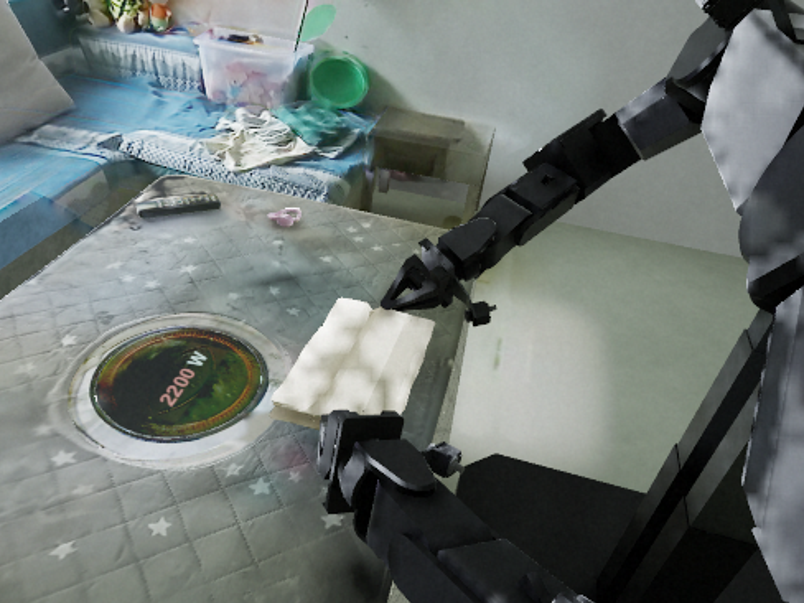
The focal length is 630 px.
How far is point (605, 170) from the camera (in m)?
0.993
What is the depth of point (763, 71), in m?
0.521
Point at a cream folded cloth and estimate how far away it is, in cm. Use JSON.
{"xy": [364, 376], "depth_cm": 75.3}
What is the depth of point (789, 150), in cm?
42.5
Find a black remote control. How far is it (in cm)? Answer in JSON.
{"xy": [213, 200], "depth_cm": 121.7}
